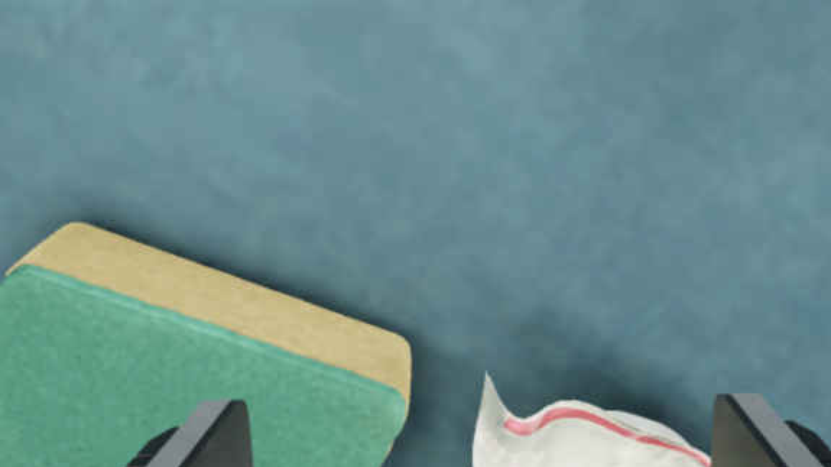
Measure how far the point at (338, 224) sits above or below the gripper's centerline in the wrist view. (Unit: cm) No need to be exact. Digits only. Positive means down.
-3
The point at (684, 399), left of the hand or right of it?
right
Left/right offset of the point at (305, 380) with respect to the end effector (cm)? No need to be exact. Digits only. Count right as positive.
-4
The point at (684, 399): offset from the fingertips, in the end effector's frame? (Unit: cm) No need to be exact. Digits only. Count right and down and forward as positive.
6, 3, 9
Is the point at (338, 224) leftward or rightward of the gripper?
left
